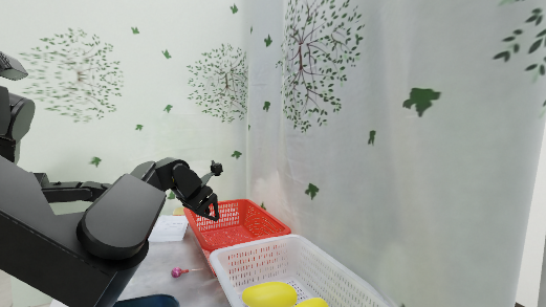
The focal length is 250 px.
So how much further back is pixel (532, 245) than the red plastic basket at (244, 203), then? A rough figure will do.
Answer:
about 59 centimetres
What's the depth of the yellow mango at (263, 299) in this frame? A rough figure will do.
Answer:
about 54 centimetres
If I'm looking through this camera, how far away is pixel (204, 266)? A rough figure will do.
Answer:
about 72 centimetres
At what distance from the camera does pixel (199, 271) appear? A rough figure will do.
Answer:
about 69 centimetres
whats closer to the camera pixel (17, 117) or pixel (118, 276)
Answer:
pixel (118, 276)
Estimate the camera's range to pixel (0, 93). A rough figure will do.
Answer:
about 50 centimetres
